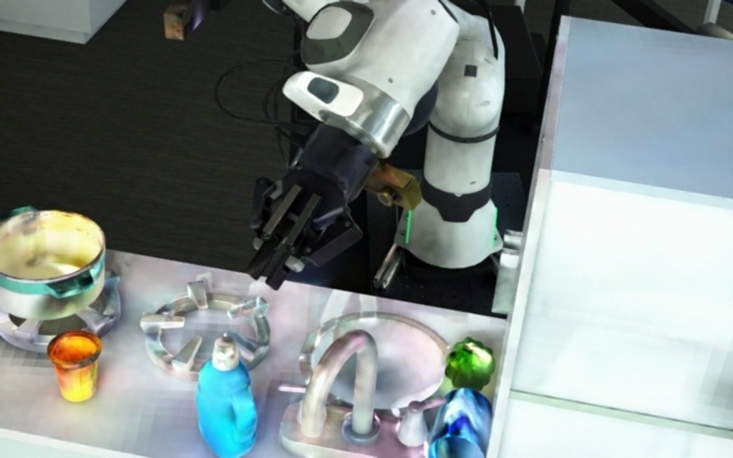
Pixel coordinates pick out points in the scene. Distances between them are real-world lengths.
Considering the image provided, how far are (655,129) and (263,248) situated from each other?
0.448m

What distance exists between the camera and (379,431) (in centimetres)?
112.4

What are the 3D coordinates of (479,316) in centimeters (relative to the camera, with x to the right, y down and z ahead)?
(12.7, 9.8, 131.6)

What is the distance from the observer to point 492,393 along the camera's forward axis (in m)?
1.214

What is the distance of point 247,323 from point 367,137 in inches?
9.74

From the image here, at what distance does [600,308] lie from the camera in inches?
36.50

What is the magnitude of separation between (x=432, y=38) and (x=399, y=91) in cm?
6.8

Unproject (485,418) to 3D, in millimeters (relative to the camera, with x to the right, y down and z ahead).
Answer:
(113, 180, 1109)

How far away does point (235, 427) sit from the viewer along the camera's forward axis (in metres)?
1.072

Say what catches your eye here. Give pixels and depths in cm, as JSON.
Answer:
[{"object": "cream pot", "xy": [45, 268], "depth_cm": 128.7}, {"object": "blue dish soap bottle", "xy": [232, 403], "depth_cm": 106.2}, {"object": "yellow-orange cup", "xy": [76, 380], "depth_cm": 114.1}]

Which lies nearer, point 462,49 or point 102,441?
point 102,441

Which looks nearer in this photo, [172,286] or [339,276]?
[172,286]

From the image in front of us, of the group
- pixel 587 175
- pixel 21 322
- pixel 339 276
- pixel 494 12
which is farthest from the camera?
pixel 494 12

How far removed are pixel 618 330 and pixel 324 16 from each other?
1.760ft

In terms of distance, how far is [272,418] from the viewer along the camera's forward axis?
1162mm

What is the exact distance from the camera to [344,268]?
6.704 feet

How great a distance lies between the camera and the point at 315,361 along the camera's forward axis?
4.131 feet

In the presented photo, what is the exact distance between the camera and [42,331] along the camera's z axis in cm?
124.4
